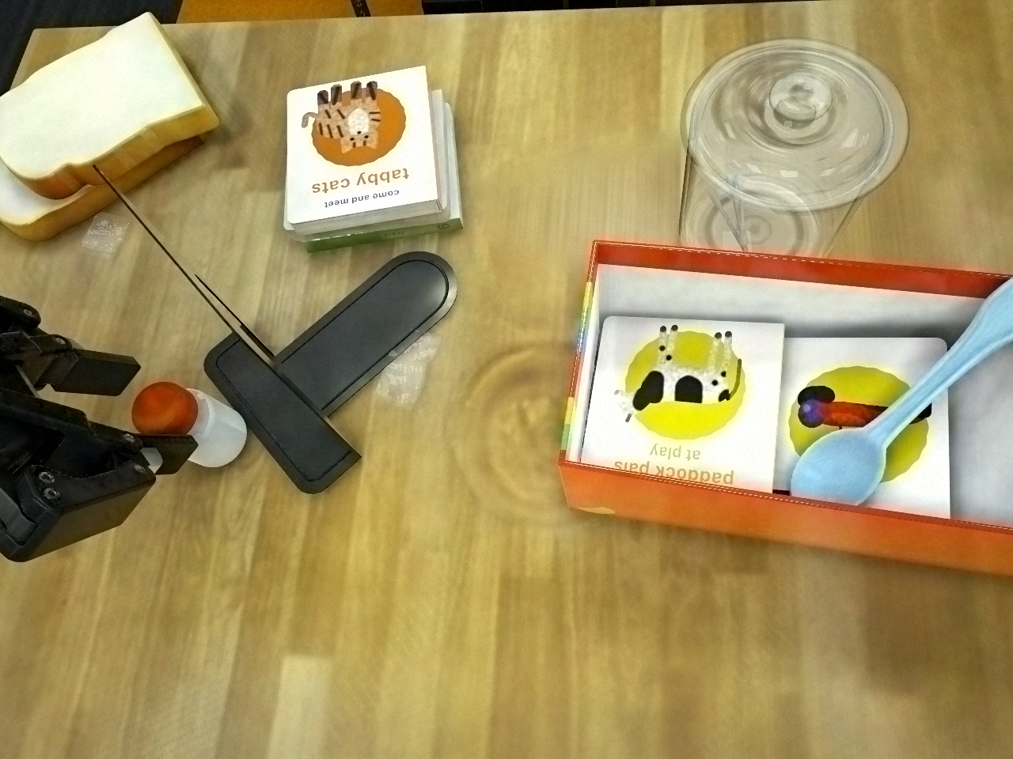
which one closer to camera, the black bookend or the clear plastic lid at (835, 114)? Use a full sentence.
=> For the black bookend versus the clear plastic lid at (835, 114), closer to the camera is the clear plastic lid.
For my lab report, what is the width of the clear plastic lid at (835, 114)? A rough figure will do. Use a full sentence.
=> For the clear plastic lid at (835, 114), the width is 10 centimeters.
Depth comparison between the light blue spoon and the book at (457, 217): which is farther? Use a full sentence.
=> Of the light blue spoon and the book at (457, 217), the one sitting further away is the book.
